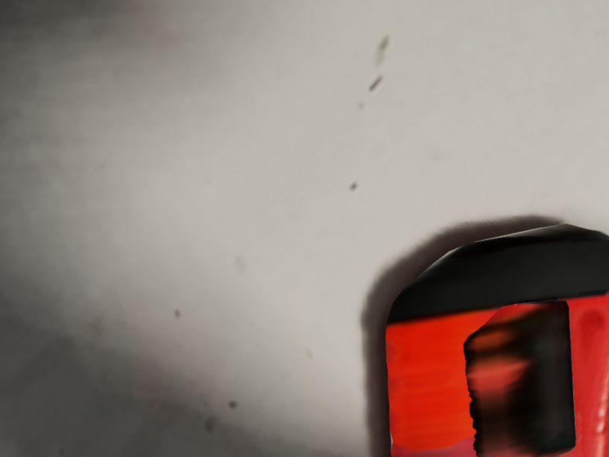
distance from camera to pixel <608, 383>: 178 mm
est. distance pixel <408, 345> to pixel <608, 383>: 50 mm
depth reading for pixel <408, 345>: 183 mm
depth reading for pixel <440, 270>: 184 mm
